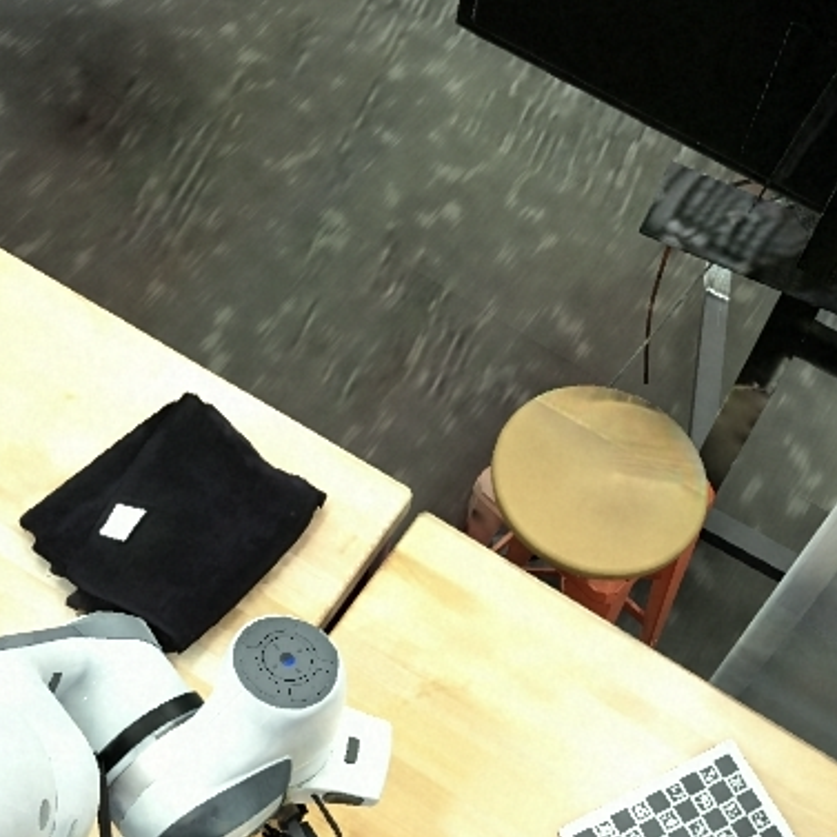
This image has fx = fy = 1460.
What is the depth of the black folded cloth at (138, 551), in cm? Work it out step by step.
True span ~ 23.3 cm
Edge pixels: (73, 609), (256, 448)
Span in the image = sqrt((256 - 73)**2 + (609 - 448)**2) = 244 px
Depth = focal length * true span / span in the image = 1460 * 23.3 / 244 = 139.4 cm
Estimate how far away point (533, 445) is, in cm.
183.9
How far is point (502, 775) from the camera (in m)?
1.367
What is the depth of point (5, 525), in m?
1.406
